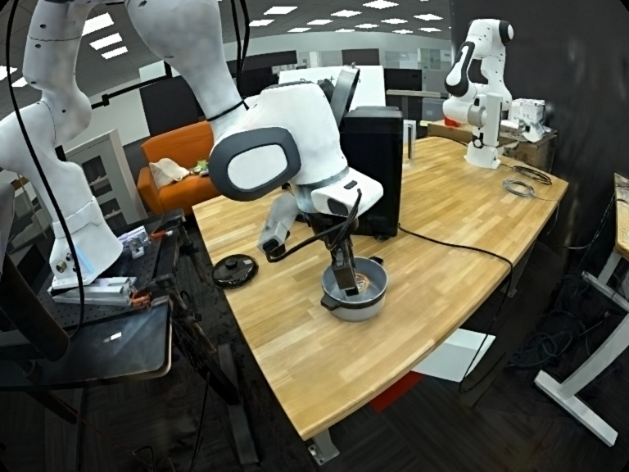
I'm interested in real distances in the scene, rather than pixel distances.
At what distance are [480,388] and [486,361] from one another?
0.152 m

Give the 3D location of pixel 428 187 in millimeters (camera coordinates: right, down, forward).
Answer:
(422, -180, 909)

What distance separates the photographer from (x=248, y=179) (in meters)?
0.296

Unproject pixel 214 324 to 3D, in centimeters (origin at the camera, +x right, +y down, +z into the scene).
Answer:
(-56.8, 50.3, 139.2)

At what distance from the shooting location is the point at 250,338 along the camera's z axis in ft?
1.509

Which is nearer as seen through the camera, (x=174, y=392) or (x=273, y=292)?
(x=273, y=292)

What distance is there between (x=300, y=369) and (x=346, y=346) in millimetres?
89

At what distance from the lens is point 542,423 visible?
651 mm

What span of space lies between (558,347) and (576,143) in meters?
1.323

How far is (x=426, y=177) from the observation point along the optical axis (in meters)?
0.985

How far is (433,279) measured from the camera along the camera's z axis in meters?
0.535

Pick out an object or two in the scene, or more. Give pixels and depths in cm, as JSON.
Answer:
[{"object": "black pot lid", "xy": [237, 271], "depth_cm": 59.6}]

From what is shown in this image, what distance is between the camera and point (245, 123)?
0.940 feet

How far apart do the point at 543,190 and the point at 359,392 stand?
112.6 cm

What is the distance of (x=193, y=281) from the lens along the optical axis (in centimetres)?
170.9

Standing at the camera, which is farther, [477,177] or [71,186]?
[477,177]

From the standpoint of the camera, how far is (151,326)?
0.403m

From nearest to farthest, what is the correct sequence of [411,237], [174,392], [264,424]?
[411,237]
[264,424]
[174,392]
